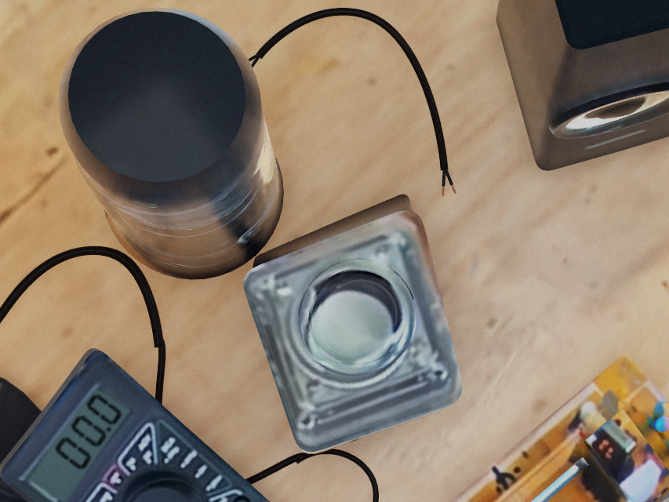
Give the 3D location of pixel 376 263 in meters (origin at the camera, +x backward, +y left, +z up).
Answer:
(-1.013, -0.016, -0.005)

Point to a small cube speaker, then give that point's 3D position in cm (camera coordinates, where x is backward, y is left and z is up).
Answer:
[329, 351], at (-101.0, 0.2, -3.9)

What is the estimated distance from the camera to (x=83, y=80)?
88.8cm

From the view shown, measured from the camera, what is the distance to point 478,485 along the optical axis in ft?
3.49

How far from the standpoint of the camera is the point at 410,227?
1017 mm

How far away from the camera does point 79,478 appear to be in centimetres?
102.2

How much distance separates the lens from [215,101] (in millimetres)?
886

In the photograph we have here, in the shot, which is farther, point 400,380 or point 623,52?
point 400,380

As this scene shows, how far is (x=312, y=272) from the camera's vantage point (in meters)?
1.01

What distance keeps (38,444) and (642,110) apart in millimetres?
273

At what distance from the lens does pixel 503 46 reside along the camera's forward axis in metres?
1.09

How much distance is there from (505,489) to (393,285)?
4.28 inches

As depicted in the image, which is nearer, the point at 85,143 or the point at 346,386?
the point at 85,143

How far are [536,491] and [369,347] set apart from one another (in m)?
0.11

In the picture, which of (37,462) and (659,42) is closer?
(659,42)

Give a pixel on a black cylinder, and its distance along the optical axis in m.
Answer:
[157, 130], 0.884 m

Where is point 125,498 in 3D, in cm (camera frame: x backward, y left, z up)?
(-102.6, 8.3, -9.8)

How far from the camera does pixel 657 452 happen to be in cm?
106.6

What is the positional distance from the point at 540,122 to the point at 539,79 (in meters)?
0.04
